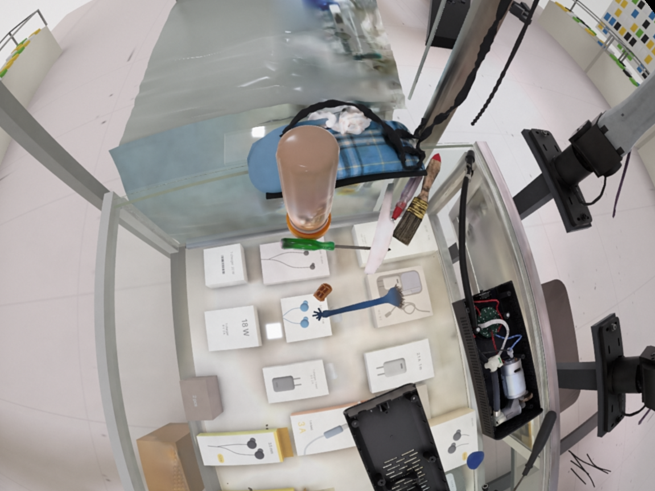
Is the bottle at (313,174) nearer to the point the photo was taken from than the black plastic case at (396,426)?
[1] No [2] Yes
-> [2]
The white plastic knife at (384,238): less than 0.17 meters from camera?
[1] Yes [2] No
-> [2]
Estimate the camera's range to the point at (400,93).
[1] 0.867 meters [2] 2.648 meters [3] 1.515 meters [4] 0.496 meters
-> [4]
So how far away from us is the black hose at (463,272) in this picture?
[1] 0.071 meters [2] 0.307 meters [3] 0.148 meters [4] 0.640 meters
-> [2]
Camera distance of the blue plaid bag at (368,161)?
[1] 0.326 meters [2] 0.097 meters [3] 0.145 meters [4] 0.217 meters
-> [1]
Tell me how far into the scene the paintbrush at (421,206) sits, measured from the camera.
[1] 0.212 meters [2] 0.350 meters [3] 0.577 meters
-> [2]
